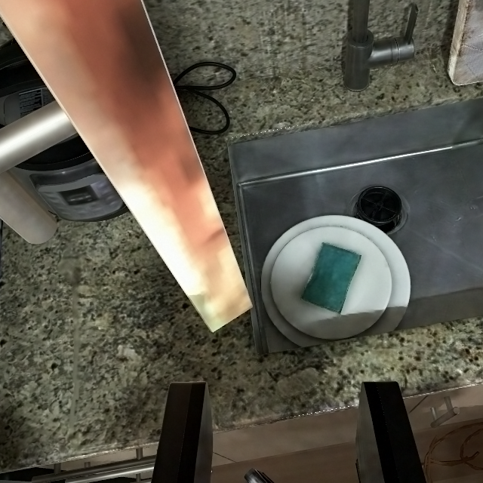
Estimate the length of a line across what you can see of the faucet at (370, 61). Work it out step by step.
True size ≈ 8.9 cm
Edges: (345, 59), (396, 63)
Apparent size = √((396 - 345)² + (63 - 59)²) = 51 px
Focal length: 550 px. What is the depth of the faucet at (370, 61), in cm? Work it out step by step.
Distance = focal length · true size / apparent size = 550 · 8.9 / 51 = 96.0 cm
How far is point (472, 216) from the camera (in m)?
1.038
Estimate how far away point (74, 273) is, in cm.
87.9
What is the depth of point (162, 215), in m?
0.128
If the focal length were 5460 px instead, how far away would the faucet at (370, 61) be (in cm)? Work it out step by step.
Distance = focal length · true size / apparent size = 5460 · 8.9 / 51 = 952.8 cm
